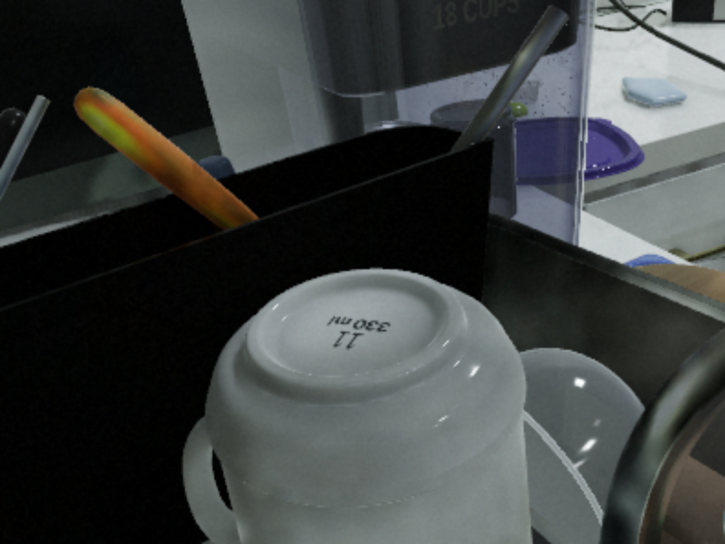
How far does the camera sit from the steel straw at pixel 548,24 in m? 0.218 metres.
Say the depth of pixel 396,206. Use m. 0.219 metres.
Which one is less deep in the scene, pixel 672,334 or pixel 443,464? Pixel 443,464.
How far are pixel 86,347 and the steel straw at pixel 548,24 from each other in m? 0.173 metres.
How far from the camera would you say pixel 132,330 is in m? 0.184 metres.
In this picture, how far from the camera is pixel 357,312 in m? 0.177 metres.
